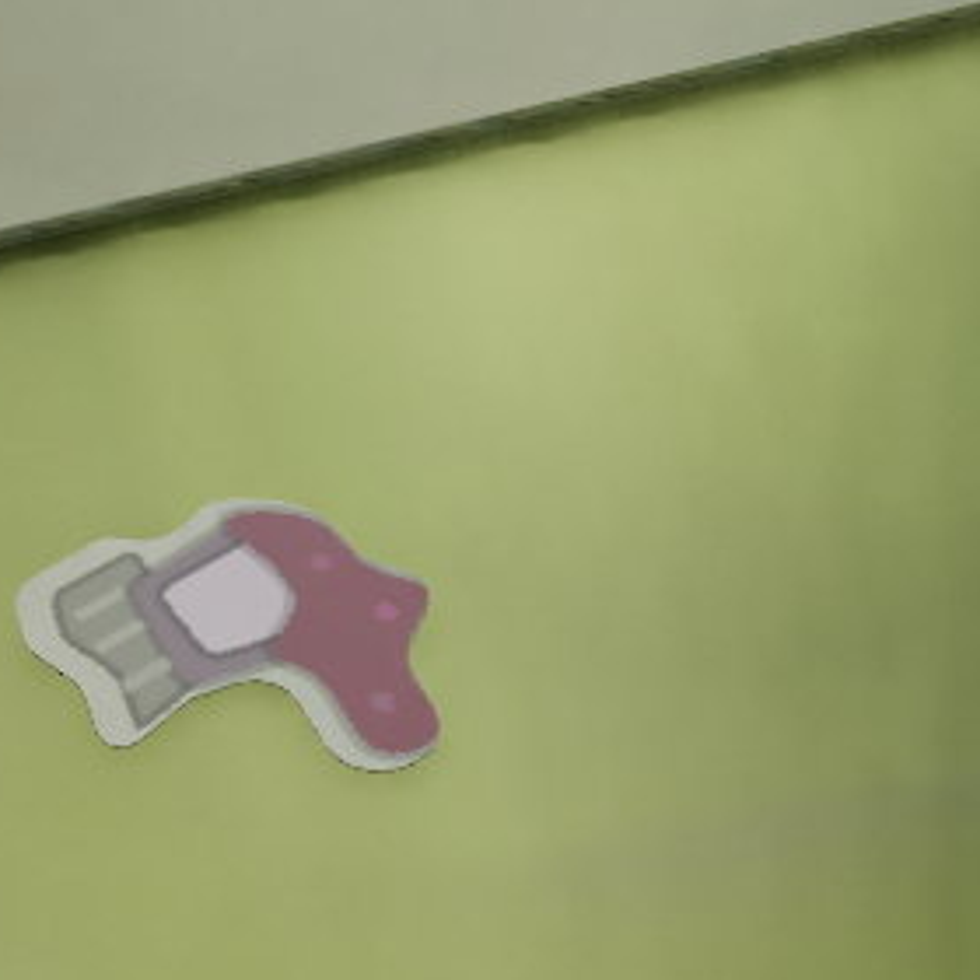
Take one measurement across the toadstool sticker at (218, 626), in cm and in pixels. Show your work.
Physical span ≈ 3.0 cm
Edge pixels: (17, 607), (408, 644)
Span in pixels = sqrt((408 - 17)^2 + (644 - 607)^2) = 393 px
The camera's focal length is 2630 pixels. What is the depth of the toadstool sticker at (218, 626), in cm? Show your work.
Distance from the camera = focal length * physical span / span in pixels = 2630 * 3.0 / 393 = 20.1 cm
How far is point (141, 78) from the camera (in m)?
0.243
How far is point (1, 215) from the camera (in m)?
0.230
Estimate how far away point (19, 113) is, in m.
0.239
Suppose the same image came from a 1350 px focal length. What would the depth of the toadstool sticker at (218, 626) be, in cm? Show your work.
Distance from the camera = focal length * physical span / span in pixels = 1350 * 3.0 / 393 = 10.3 cm
